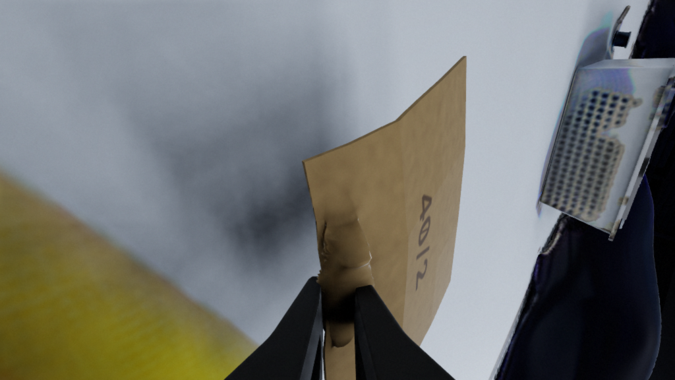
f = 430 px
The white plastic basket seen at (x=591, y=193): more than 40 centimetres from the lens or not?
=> yes
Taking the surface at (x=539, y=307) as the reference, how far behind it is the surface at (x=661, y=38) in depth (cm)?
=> approximately 37.2 centimetres
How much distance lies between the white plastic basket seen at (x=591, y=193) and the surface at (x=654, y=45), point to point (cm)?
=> approximately 100.6 centimetres
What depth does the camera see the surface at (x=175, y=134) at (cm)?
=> approximately 11.9 centimetres
